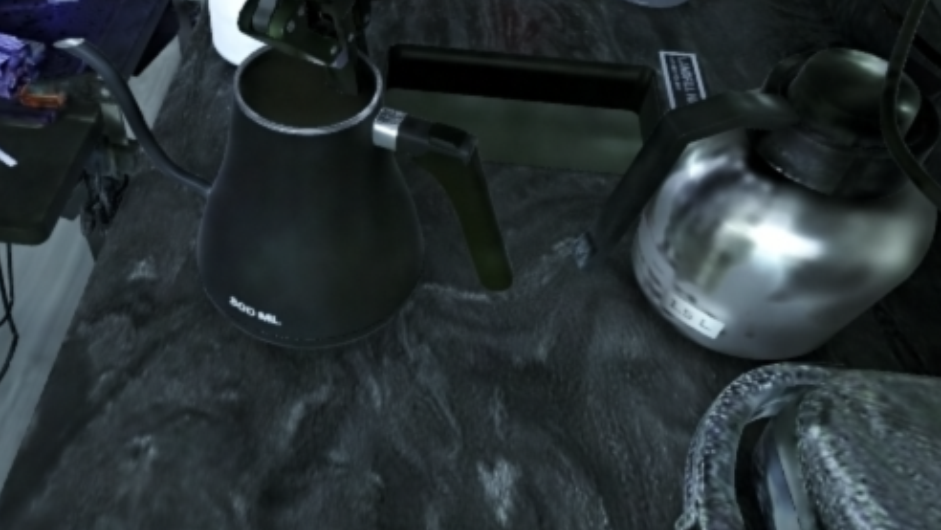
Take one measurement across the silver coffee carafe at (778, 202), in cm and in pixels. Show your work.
Physical size: about 16.3 cm
Edge pixels: (644, 301), (854, 147)
Size in pixels = sqrt((854 - 644)^2 + (301 - 147)^2) = 260 px
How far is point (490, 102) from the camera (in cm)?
91.9
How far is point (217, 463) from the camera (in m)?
0.476
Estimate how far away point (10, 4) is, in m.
0.961
